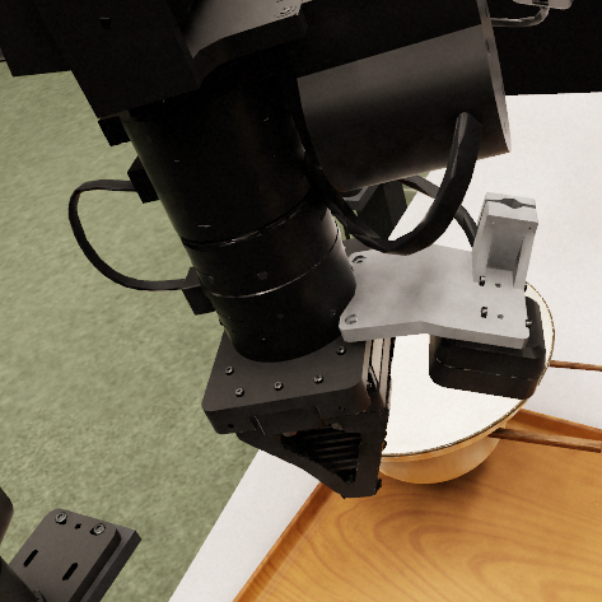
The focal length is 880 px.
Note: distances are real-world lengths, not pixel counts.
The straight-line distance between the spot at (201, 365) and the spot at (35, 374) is 40.7 centimeters.
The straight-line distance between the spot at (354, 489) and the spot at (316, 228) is 13.9 centimeters.
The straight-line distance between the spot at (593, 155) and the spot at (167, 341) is 120.2 centimeters.
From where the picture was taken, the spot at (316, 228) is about 32.6 centimeters away.
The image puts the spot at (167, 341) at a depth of 189.3 centimeters.
